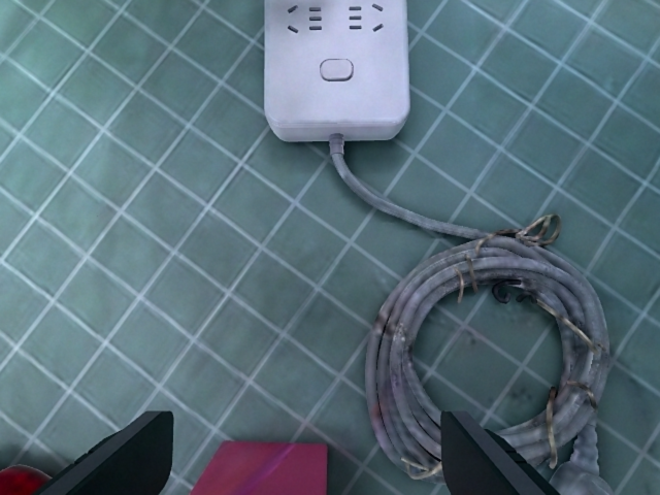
Prompt: How far are the pincers' tips from the power strip cable, in centimeters? Answer in a sentence.
Response: It's 14.3 centimeters.

Prompt: How much does the wrist need to advance for the fingertips to be even with the gray coiled power cord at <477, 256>, in centimeters? Tell me briefly.
Response: 8.7 centimeters or so.

Prompt: how far is the surface at <655, 491> away from the gripper tips
Report lengths in centimeters. Tell me briefly.
Response: My estimate: 26.4 centimeters.

Prompt: camera image wise should i go up or down to be aiming at the gray coiled power cord
Answer in a sentence.
Response: Shift up, then it points at the gray coiled power cord.

Prompt: What advance is still needed to bring the fingertips level with the surface at <201, 230>, in centimeters? Tell me briefly.
Response: 10.5 centimeters in the pointing direction.

